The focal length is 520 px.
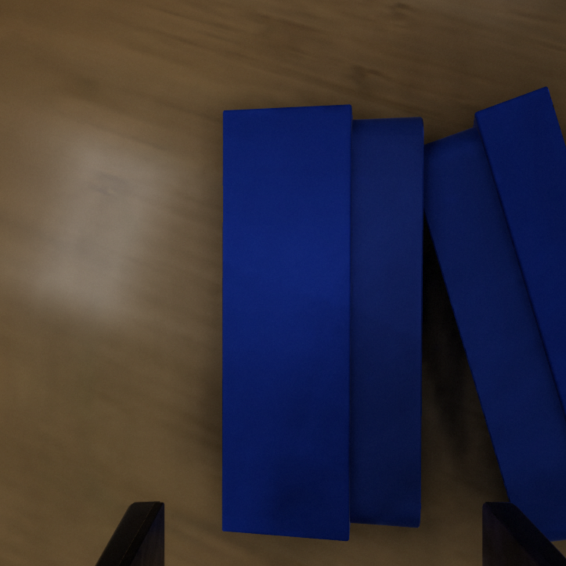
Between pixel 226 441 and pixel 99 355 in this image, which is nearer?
pixel 226 441

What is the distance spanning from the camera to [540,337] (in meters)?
0.144

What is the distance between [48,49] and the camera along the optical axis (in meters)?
0.201

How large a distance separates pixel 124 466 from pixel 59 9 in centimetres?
17.5

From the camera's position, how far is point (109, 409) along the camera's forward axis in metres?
0.197

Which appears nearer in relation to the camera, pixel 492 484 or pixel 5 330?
pixel 492 484

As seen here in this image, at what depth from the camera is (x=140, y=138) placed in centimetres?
19.5

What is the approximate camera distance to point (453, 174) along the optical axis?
14.9 cm

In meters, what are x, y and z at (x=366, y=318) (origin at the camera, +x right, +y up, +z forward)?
(0.024, -0.010, 0.152)

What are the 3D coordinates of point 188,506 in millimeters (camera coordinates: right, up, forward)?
(-35, -83, 192)

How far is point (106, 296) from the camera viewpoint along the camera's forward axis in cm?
19.7

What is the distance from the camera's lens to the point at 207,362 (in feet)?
0.626

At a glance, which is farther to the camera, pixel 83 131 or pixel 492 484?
pixel 83 131

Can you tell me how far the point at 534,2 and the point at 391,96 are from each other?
0.054 m

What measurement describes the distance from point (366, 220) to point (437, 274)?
0.135 ft

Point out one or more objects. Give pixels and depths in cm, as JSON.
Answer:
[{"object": "blue building block", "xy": [329, 371], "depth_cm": 15.2}]

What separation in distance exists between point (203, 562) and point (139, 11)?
204 millimetres

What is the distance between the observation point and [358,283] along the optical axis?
15.2 cm
